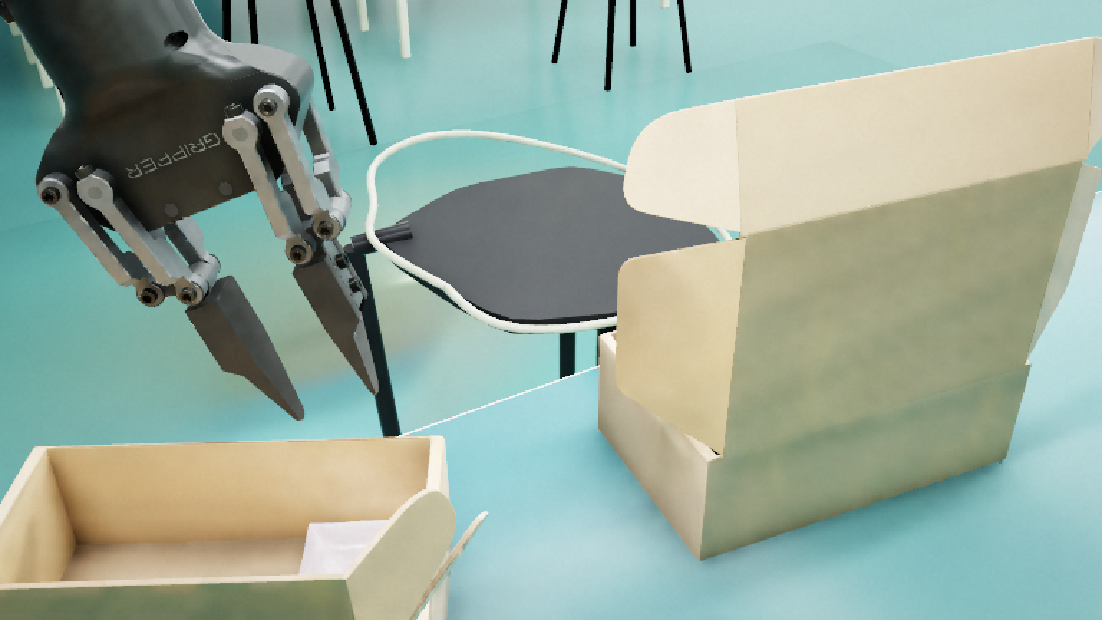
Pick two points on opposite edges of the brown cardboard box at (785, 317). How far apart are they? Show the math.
Physical size ≈ 20.7 cm
Endpoints: (599, 350), (1073, 268)
Apparent size = √((1073 - 599)² + (350 - 268)²) = 481 px
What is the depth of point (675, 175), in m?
0.372
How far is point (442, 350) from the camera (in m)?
1.921
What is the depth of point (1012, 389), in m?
0.482
